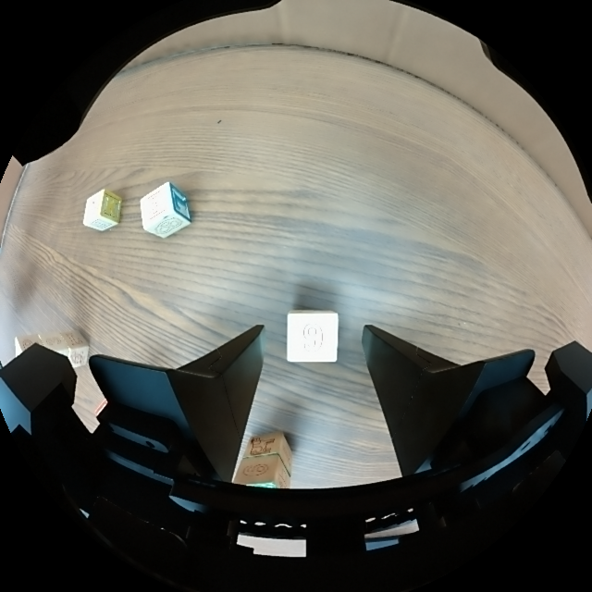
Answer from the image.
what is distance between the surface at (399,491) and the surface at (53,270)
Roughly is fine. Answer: 15 in.
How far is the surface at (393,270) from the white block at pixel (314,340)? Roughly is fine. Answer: 3 in.
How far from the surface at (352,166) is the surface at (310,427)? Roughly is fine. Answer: 9 in.
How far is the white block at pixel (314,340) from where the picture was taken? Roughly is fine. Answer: 5 in.
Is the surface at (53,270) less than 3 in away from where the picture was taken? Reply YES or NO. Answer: NO.
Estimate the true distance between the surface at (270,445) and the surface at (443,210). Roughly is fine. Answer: 10 in.
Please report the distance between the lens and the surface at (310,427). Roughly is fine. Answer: 6 in.
